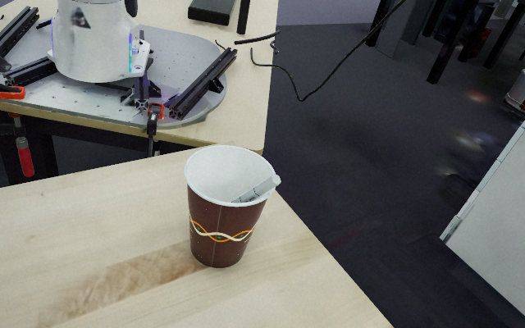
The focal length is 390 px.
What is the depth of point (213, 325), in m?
0.362
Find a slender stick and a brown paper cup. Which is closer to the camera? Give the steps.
Slender stick: at (248, 194), depth ≈ 36.4 cm
Brown paper cup: at (209, 184), depth ≈ 41.9 cm
Comparison: 36.4 < 41.9
Closer: slender stick
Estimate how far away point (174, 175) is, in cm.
51.3
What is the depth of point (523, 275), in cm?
138.7
